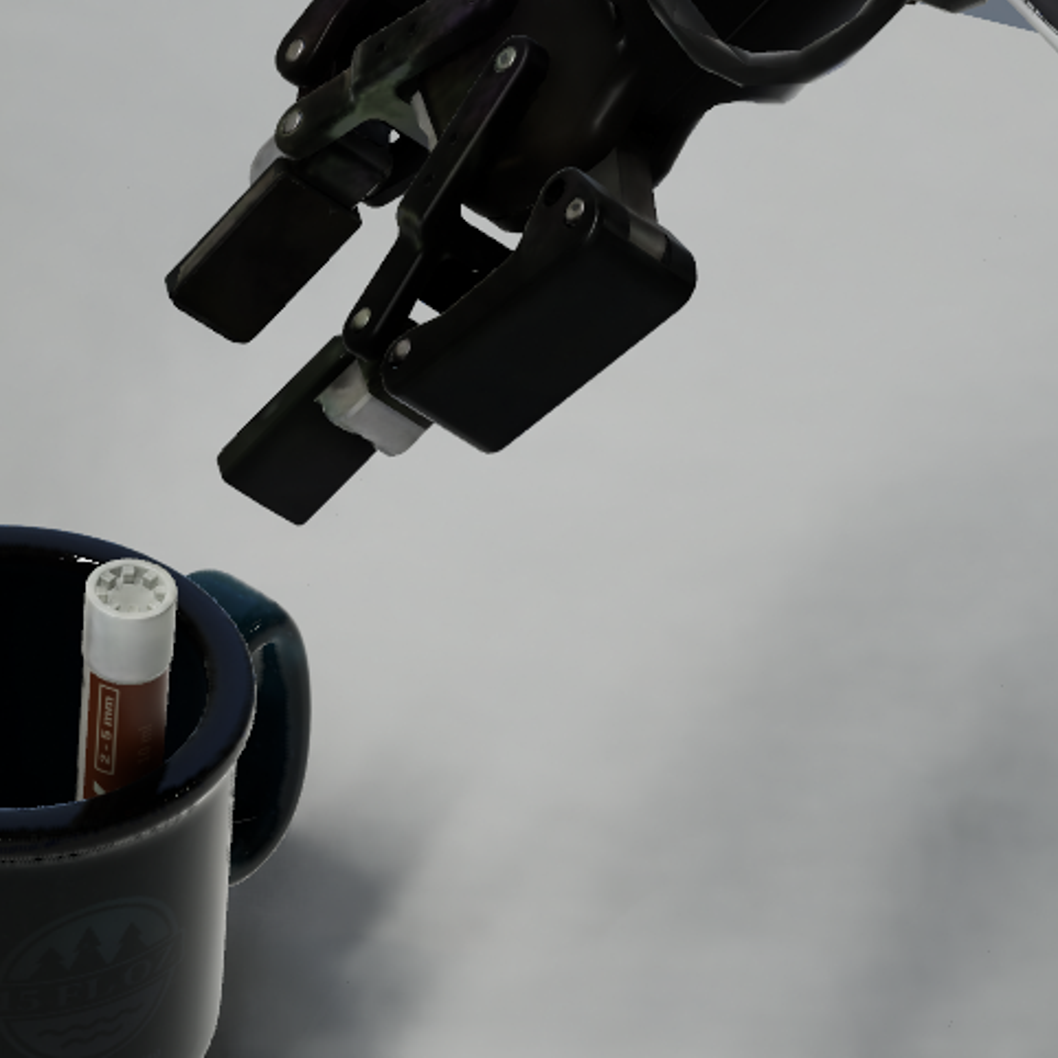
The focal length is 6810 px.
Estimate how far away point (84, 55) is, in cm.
174.4
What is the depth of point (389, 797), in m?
1.510
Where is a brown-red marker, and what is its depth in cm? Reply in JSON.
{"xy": [121, 740], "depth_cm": 136.0}
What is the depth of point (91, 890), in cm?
136.4
